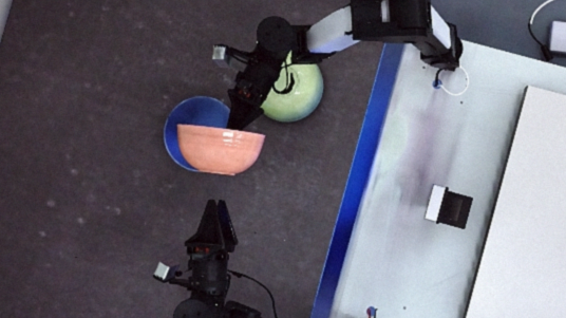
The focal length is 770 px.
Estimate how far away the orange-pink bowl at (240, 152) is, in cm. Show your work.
Real size ≈ 13.1 cm
Edge pixels: (178, 146), (258, 155)
Size in pixels = √((258 - 178)² + (155 - 146)²) = 81 px
Depth = focal length · real size / size in pixels = 770 · 13.1 / 81 = 124.5 cm
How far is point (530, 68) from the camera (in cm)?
156.4
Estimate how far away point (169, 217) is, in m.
1.57
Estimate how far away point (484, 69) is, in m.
1.57
